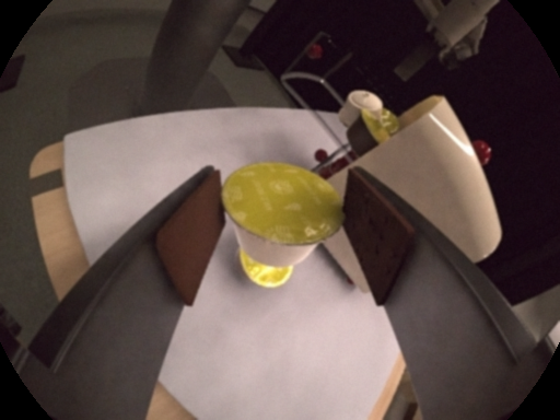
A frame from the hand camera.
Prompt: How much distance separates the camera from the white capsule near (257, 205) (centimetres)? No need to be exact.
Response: 8cm.

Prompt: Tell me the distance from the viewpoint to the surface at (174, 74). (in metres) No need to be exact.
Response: The camera is 0.37m from the surface at (174, 74).

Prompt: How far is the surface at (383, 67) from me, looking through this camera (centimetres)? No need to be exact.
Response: Depth: 113cm.

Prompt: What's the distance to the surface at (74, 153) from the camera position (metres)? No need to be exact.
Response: Somewhere near 0.12m.

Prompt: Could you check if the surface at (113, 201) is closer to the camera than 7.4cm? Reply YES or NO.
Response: NO

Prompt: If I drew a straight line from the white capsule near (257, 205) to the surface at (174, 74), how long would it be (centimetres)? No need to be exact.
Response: Roughly 47cm.

